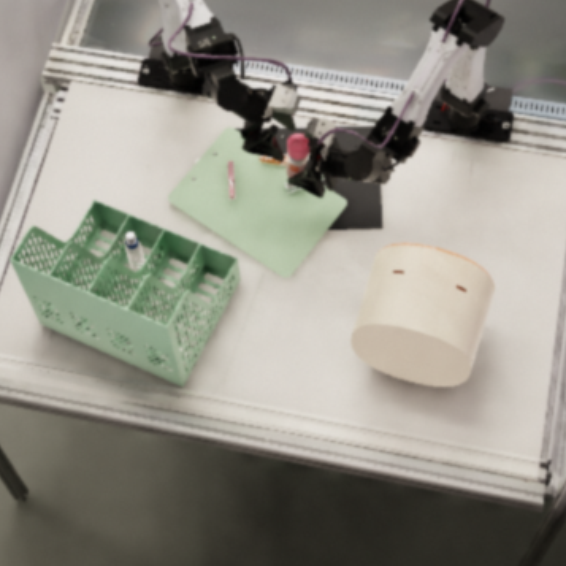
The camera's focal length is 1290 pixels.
Distance of the white storage box @ (413, 311) from the lens?

2.28 metres

Okay, how far behind the green file rack @ (145, 328) does the point at (119, 0) sit?

0.63 metres

Of the two, the point at (371, 525) and the green clipboard folder @ (270, 217), which is closest to the camera?

The green clipboard folder @ (270, 217)

How far off is the green clipboard folder @ (270, 217) from the white storage box @ (413, 311)?

0.48 metres

So how far is the point at (422, 195) from the green file rack @ (145, 328)?

0.70 metres

What distance is the point at (422, 195) from the camera at?

2.67 metres

What depth would a depth sensor at the camera report for the point at (522, 10)?

2.89 metres

